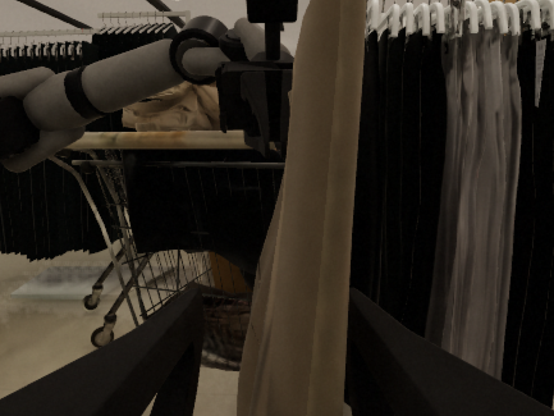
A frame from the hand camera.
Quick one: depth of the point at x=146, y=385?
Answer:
Approx. 76 mm
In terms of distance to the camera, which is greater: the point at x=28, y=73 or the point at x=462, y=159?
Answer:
The point at x=462, y=159
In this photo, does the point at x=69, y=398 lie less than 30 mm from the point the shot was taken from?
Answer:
No
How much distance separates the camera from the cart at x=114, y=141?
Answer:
Approx. 731 mm
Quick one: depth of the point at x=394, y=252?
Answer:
Approx. 791 mm
